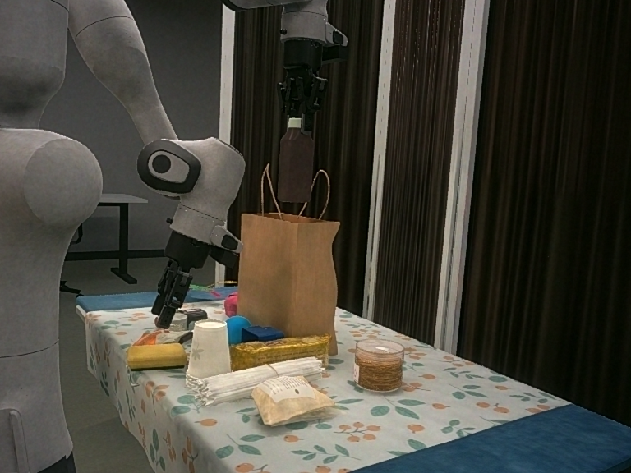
| the spot at pixel 52,245 / the round clear tub at 384,371 distance (centimetres) | 56 |
| the yellow sponge at 148,354 distance to camera (centimetres) | 101 |
| the brown paper bag at 281,248 rearward offset from the round clear tub at 384,371 (centimetres) | 14 |
